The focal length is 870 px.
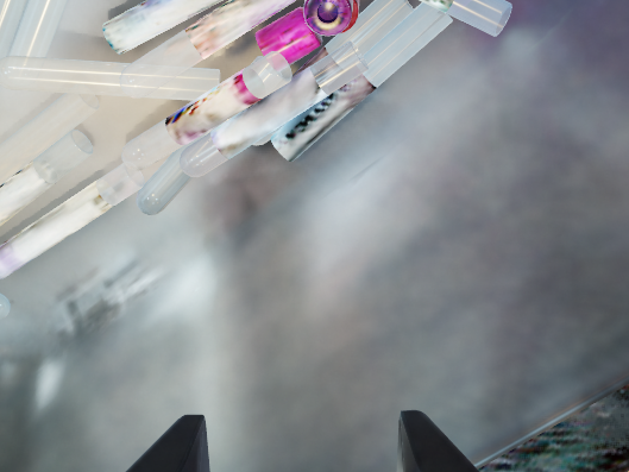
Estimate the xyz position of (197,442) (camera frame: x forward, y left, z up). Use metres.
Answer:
(0.105, 0.014, -0.025)

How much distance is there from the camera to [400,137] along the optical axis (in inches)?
11.41

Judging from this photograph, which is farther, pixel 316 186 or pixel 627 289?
pixel 316 186

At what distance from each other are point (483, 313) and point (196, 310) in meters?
0.134

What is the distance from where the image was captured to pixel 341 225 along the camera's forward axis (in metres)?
0.273

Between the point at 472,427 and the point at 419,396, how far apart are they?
0.019 m

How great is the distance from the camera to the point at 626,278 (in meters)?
0.172

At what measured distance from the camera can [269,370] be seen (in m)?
0.241

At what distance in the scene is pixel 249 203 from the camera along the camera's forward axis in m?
0.331

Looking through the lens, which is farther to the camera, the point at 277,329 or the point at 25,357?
the point at 25,357

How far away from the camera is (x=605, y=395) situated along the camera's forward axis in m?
0.158

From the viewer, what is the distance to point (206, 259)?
32.9 centimetres

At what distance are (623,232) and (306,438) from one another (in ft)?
0.286

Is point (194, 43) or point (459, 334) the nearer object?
point (459, 334)

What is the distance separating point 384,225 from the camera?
0.835 ft

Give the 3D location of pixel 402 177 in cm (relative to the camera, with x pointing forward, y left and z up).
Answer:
(26.8, -2.7, 1.8)

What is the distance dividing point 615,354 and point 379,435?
0.181 feet
